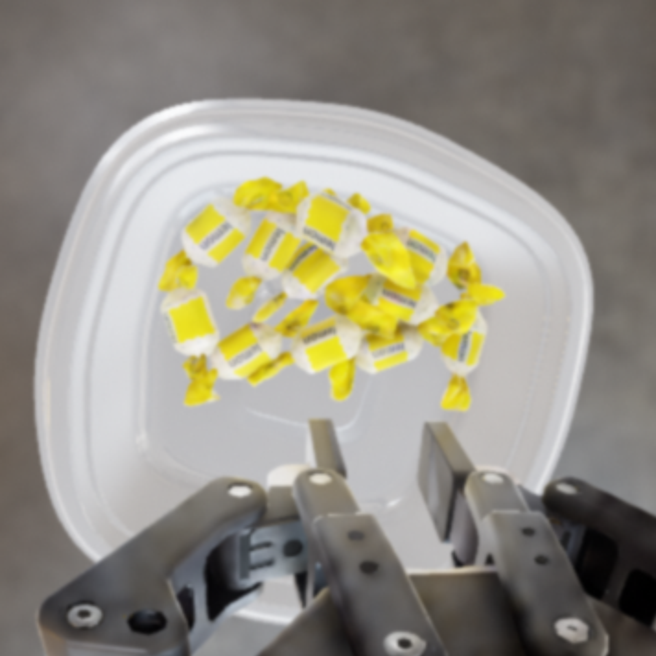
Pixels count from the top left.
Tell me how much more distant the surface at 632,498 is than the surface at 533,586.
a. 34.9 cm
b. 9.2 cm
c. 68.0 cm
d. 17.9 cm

d

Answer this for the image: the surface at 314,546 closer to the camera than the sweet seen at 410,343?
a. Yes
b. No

a

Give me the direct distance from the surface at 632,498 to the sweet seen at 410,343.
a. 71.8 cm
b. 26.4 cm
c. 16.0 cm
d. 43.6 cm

c

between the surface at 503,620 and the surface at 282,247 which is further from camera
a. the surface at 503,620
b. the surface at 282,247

b

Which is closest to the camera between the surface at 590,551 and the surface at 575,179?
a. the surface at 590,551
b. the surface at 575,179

a

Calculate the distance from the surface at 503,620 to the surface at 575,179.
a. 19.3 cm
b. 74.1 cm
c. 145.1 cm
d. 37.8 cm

a

